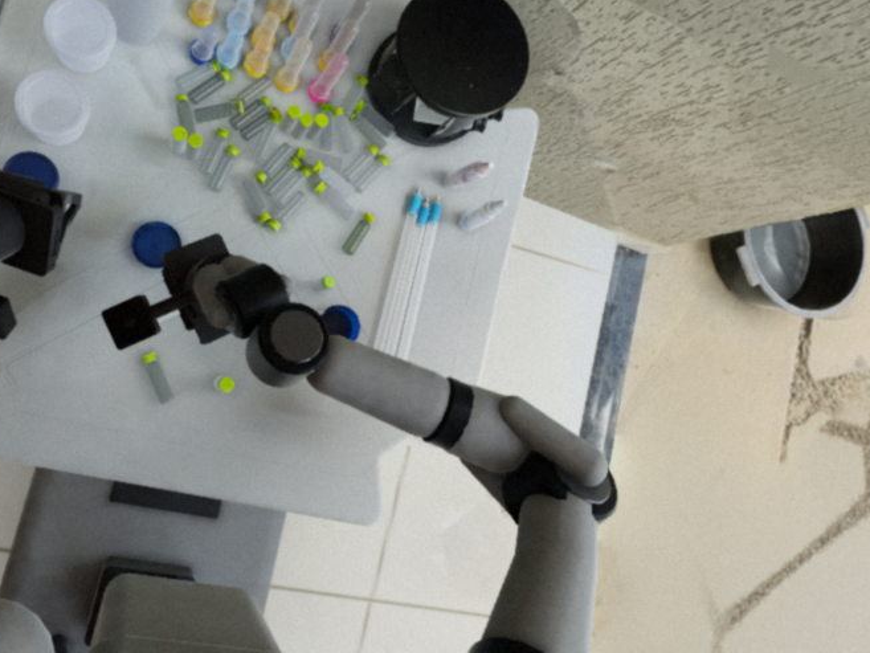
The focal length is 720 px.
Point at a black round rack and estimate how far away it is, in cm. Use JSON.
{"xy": [453, 62], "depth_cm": 92.9}
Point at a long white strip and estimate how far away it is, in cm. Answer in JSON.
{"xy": [404, 293], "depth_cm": 101.3}
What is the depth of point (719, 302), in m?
2.061
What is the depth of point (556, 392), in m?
1.857
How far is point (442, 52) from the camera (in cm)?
92.6
